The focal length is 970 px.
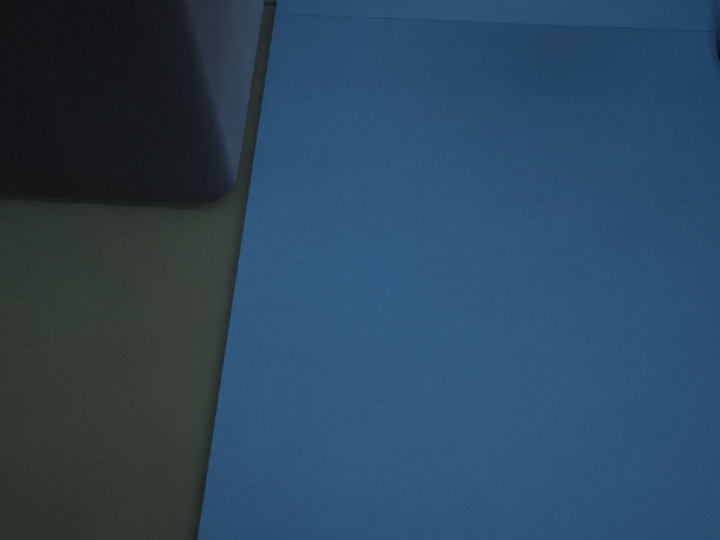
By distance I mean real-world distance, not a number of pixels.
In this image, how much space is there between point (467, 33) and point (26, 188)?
0.455m

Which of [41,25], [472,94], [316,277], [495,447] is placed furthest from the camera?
[472,94]

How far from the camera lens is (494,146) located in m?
0.921

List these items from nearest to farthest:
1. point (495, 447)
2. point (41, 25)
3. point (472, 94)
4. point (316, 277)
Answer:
point (41, 25) → point (495, 447) → point (316, 277) → point (472, 94)

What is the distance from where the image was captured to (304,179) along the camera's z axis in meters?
0.911

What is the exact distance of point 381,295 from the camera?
0.855 metres

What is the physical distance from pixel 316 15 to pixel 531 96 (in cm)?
23.8

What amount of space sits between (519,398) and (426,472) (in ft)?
0.329

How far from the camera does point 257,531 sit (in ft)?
2.517

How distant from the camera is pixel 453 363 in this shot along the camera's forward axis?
82.5 centimetres

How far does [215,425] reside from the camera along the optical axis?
807 mm

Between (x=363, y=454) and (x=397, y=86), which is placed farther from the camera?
(x=397, y=86)

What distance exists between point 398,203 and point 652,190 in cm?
23.4

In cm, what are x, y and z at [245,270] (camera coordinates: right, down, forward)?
(-10.3, 0.0, 87.1)

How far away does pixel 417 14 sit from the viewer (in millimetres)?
997

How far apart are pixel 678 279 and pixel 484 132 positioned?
227mm

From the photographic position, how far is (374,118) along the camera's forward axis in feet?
3.082

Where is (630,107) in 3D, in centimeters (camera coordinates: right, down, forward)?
(26.2, -15.7, 93.6)

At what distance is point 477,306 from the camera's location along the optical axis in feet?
2.780

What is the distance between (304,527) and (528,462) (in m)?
0.188

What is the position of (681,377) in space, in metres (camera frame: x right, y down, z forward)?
(0.271, 0.090, 0.812)

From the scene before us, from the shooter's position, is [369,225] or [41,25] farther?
[369,225]

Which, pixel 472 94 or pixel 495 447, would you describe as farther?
pixel 472 94
